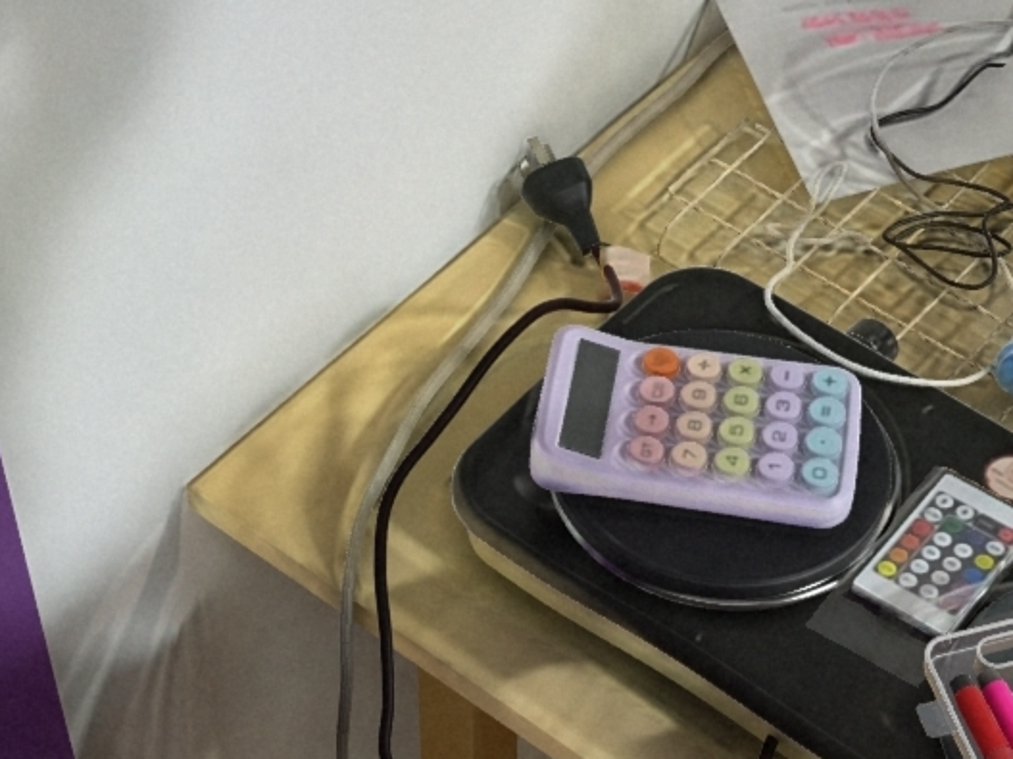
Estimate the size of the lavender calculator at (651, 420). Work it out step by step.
Real span ≈ 14.7 cm
Endpoints: (538, 404), (858, 449)
Span in pixels = sqrt((858 - 538)^2 + (449 - 404)^2) = 323 px
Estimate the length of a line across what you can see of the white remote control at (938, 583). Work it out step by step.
Real span ≈ 5.7 cm
Endpoints: (880, 537), (976, 613)
Span in pixels = sqrt((976 - 880)^2 + (613 - 537)^2) = 122 px
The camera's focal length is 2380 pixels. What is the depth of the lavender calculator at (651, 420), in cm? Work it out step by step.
Distance from the camera = focal length * real span / span in pixels = 2380 * 14.7 / 323 = 108.3 cm
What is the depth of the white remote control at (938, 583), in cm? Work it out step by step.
Distance from the camera = focal length * real span / span in pixels = 2380 * 5.7 / 122 = 111.2 cm
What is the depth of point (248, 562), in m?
1.268
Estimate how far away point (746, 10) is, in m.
1.331
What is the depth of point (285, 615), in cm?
133.4
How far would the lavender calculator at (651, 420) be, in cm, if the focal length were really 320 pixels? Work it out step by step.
Distance from the camera = focal length * real span / span in pixels = 320 * 14.7 / 323 = 14.6 cm
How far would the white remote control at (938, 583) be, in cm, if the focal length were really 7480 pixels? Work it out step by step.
Distance from the camera = focal length * real span / span in pixels = 7480 * 5.7 / 122 = 349.5 cm
